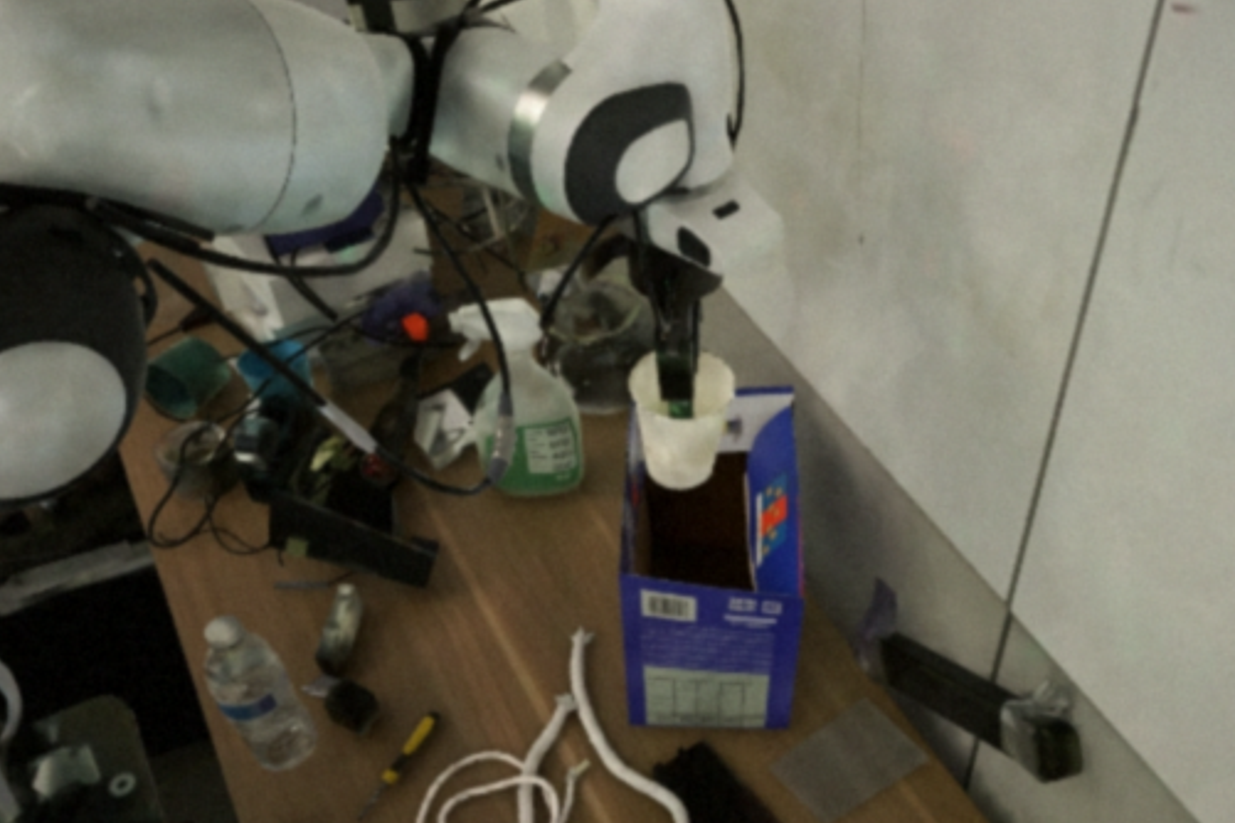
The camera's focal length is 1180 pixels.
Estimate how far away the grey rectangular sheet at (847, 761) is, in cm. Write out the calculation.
True size ≈ 8.8 cm
Edge pixels: (822, 727), (872, 795)
Size in the image = sqrt((872 - 822)^2 + (795 - 727)^2) = 84 px
Depth = focal length * true size / size in the image = 1180 * 8.8 / 84 = 123.6 cm
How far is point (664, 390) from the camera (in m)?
0.92
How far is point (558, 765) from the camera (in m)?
1.15
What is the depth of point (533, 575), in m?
1.31
